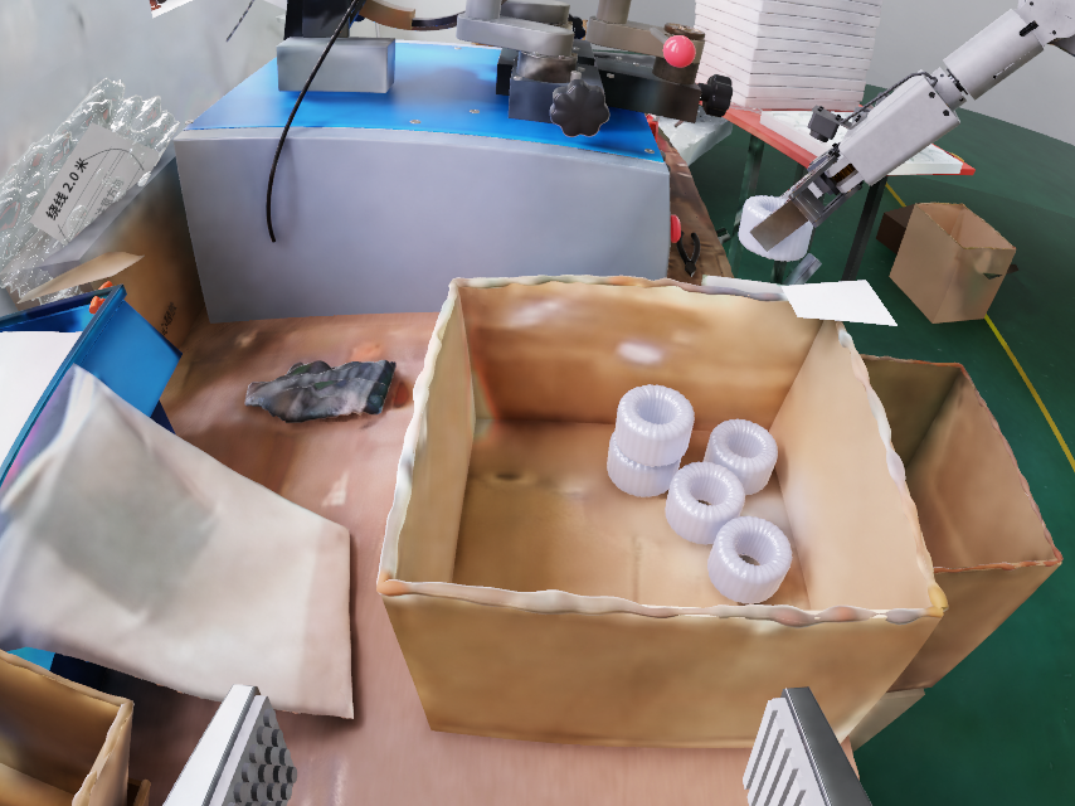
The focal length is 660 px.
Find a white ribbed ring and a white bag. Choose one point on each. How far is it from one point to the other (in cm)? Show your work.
White ribbed ring: at (669, 418), depth: about 56.3 cm
White bag: at (246, 581), depth: about 45.0 cm
Offset across the image: about 35.2 cm
Depth offset = 56.3 - 45.0 = 11.3 cm
Straight-line distance = sqrt(offset across the image^2 + depth offset^2) = sqrt(35.2^2 + 11.3^2) = 37.0 cm
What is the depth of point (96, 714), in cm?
29.4
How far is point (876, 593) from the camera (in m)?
0.40
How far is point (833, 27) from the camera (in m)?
1.16
